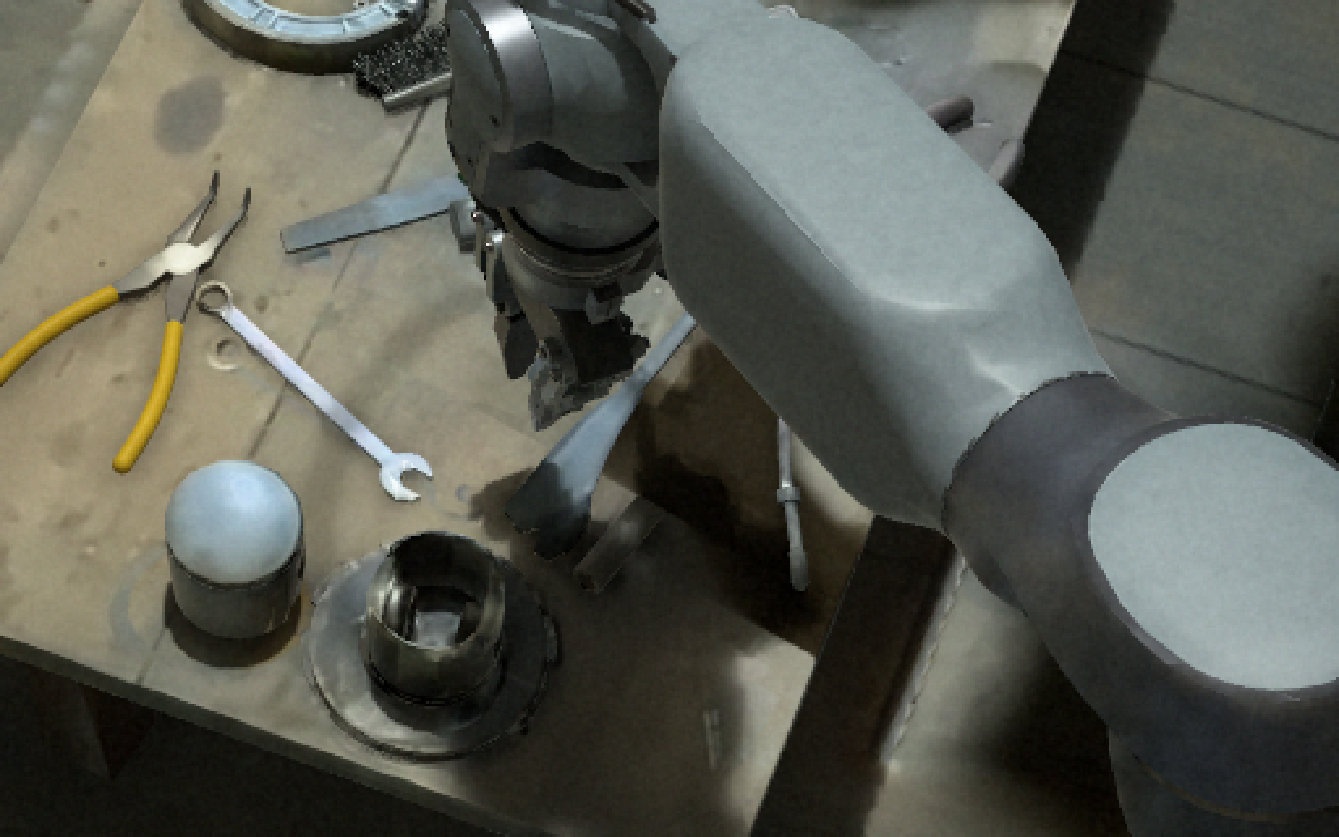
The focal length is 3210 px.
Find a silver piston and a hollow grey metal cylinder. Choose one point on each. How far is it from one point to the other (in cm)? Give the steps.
Silver piston: at (252, 571), depth ≈ 135.5 cm
Hollow grey metal cylinder: at (414, 649), depth ≈ 134.1 cm
Difference across the image ≈ 7.7 cm
Depth difference = 135.5 - 134.1 = 1.4 cm
Straight-line distance = sqrt(difference across the image^2 + depth difference^2) = sqrt(7.7^2 + 1.4^2) = 7.8 cm
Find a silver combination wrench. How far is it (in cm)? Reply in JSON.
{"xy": [286, 370], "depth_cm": 146.5}
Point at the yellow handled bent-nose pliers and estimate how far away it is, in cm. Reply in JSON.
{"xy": [189, 260], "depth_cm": 148.4}
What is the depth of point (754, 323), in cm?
102.7
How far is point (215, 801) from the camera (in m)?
1.608
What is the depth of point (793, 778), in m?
1.649
